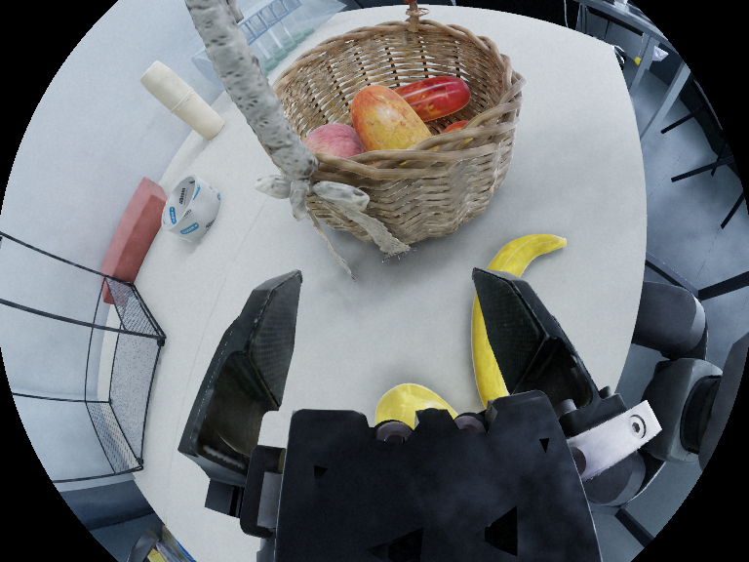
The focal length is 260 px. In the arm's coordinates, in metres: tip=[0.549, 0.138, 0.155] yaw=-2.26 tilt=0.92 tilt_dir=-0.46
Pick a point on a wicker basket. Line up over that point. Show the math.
Wicker basket: pixel (462, 193)
Going straight down, the gripper lands at: (420, 305)
Gap right in the picture ≈ 0.041 m
Gap up in the picture ≈ 0.061 m
Picture right, in the arm's axes = (cos(yaw), sin(yaw)) = (cos(-2.26), sin(-2.26)) = (-0.636, -0.772)
Picture up, in the arm's axes = (-sin(yaw), cos(yaw)) = (0.772, -0.636)
Move = gap right × picture right + gap up × picture up = 0.041 × (-0.636, -0.772) + 0.061 × (0.772, -0.636) = (0.021, -0.070) m
Target = tip + move = (0.549, 0.138) + (0.021, -0.070) = (0.570, 0.068) m
Length of the move = √(0.021² + (-0.070)²) = 0.073 m
Lined up before the move (within 0.02 m)? 0.073 ≥ 0.02, so no
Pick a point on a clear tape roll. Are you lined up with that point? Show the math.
Clear tape roll: pixel (179, 210)
Going straight down, the gripper lands at: (420, 305)
Gap right in the picture ≈ -0.333 m
Gap up in the picture ≈ 0.161 m
Picture right, in the arm's axes = (cos(yaw), sin(yaw)) = (cos(-2.26), sin(-2.26)) = (-0.636, -0.772)
Picture up, in the arm's axes = (-sin(yaw), cos(yaw)) = (0.772, -0.636)
Move = gap right × picture right + gap up × picture up = -0.333 × (-0.636, -0.772) + 0.161 × (0.772, -0.636) = (0.336, 0.155) m
Target = tip + move = (0.549, 0.138) + (0.336, 0.155) = (0.885, 0.293) m
Length of the move = √(0.336² + 0.155²) = 0.370 m
Lined up (within 0.02 m)? 0.370 ≥ 0.02, so no
